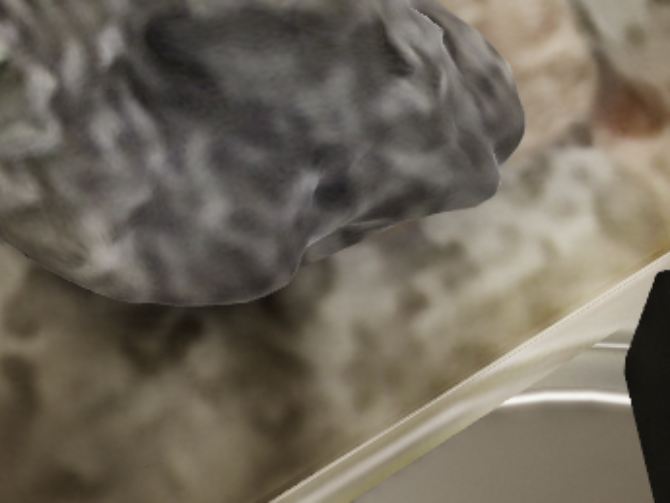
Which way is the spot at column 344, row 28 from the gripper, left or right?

That's right.

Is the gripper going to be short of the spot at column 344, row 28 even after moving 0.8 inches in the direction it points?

Yes

